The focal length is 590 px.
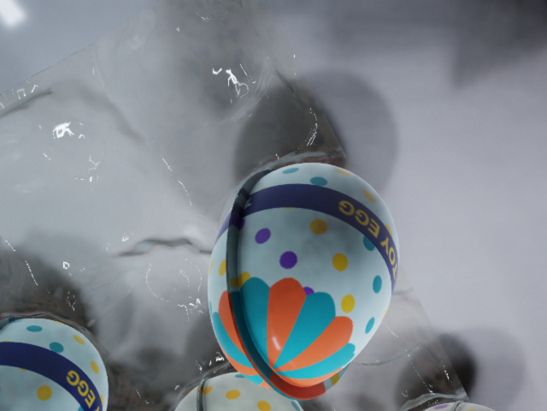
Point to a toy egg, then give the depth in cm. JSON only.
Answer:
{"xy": [273, 302], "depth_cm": 12.4}

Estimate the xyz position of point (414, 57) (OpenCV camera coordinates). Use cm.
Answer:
(4.0, -4.2, 16.8)

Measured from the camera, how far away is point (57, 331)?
0.18m

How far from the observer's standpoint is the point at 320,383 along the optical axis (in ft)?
0.45

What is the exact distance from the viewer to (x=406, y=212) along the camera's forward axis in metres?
0.19

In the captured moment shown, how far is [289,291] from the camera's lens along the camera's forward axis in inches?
4.90

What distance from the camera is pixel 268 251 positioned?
0.427ft

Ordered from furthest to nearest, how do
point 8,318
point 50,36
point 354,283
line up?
point 8,318
point 50,36
point 354,283

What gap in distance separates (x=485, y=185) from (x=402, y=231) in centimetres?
3.0

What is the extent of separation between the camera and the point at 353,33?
0.534 feet

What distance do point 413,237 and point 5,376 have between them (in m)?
0.13

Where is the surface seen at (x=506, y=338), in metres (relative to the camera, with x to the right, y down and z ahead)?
(0.088, 0.050, 0.222)

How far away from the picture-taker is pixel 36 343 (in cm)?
16.8

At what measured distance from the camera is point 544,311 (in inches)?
8.57

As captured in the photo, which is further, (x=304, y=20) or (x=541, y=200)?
(x=541, y=200)

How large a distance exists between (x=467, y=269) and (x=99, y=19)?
0.14m

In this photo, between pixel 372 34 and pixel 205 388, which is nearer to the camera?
pixel 372 34

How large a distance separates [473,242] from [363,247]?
8.1 cm
